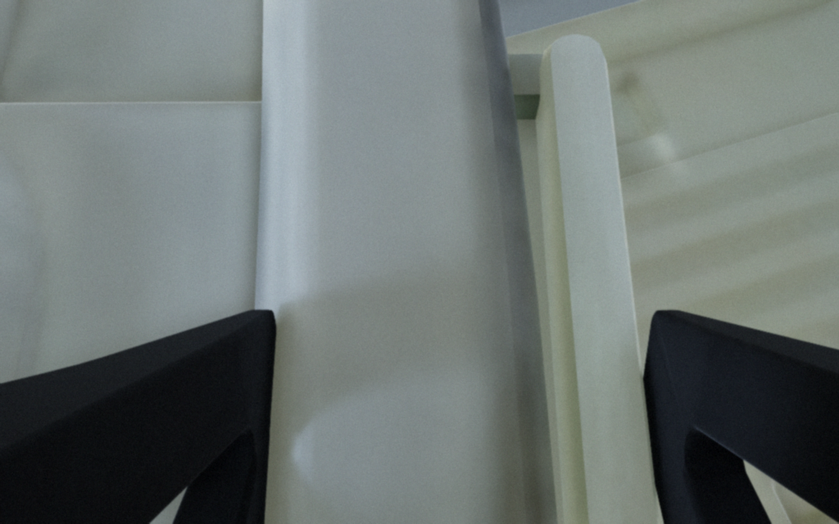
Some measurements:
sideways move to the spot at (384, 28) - Left by 1 cm.
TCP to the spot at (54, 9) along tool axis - 6 cm.
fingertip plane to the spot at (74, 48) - 5 cm.
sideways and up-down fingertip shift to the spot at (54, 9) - Left by 7 cm, up by 3 cm.
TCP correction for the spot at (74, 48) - Left by 6 cm, up by 3 cm.
